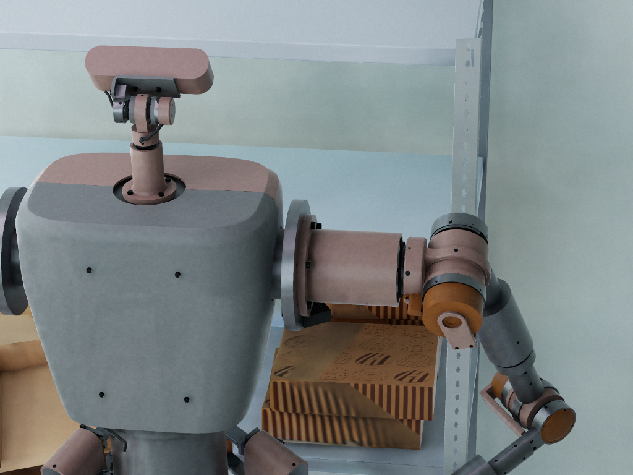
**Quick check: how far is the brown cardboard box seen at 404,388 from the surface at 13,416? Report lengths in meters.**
0.66 m

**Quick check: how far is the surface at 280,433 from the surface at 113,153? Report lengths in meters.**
0.75 m

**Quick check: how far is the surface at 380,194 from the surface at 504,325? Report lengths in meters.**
0.60 m

